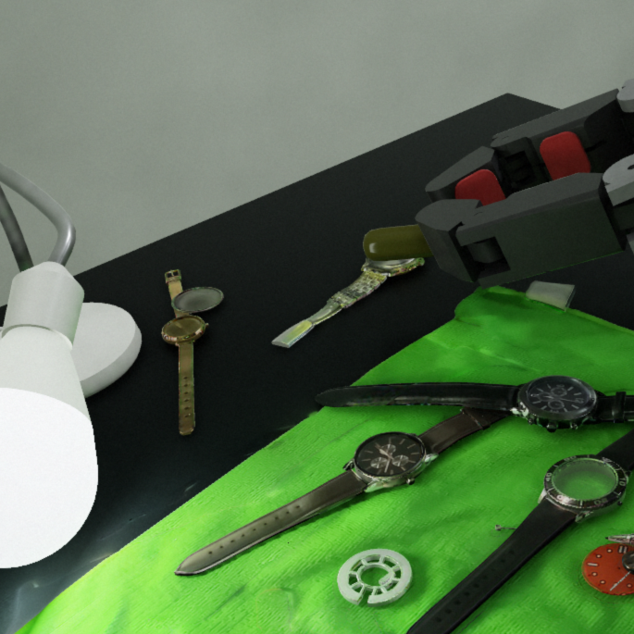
- depth to the black dial watch near (x=579, y=398): 64.0 cm
- the white plastic spacer ring near (x=404, y=565) distance from lens: 56.2 cm
- viewer distance to the gold watch near (x=179, y=331): 79.5 cm
- depth at the brown strap watch near (x=398, y=449): 63.2 cm
- the spot at pixel (x=387, y=576) depth from viewpoint: 55.8 cm
- depth to the white lamp near (x=41, y=432): 52.1 cm
- depth separation the spot at pixel (x=415, y=512) to the spot at pixel (x=149, y=61): 77.2 cm
